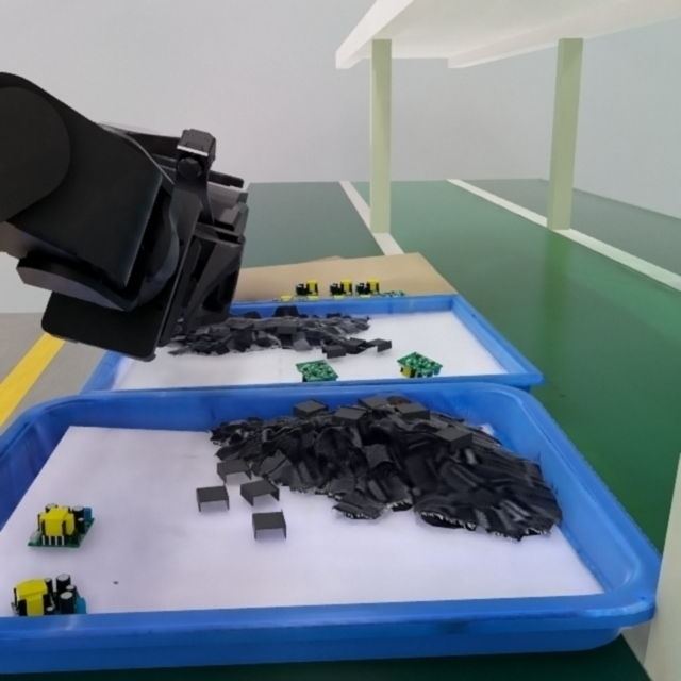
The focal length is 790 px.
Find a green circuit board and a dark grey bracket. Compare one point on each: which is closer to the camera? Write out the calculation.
Green circuit board: pixel (77, 528), depth ~ 51.4 cm
Dark grey bracket: pixel (260, 491), depth ~ 57.0 cm
Compare the depths: 51.4 < 57.0
Closer: green circuit board
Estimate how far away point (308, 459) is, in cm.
60.6
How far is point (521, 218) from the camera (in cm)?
205.9
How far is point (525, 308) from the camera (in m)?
1.153
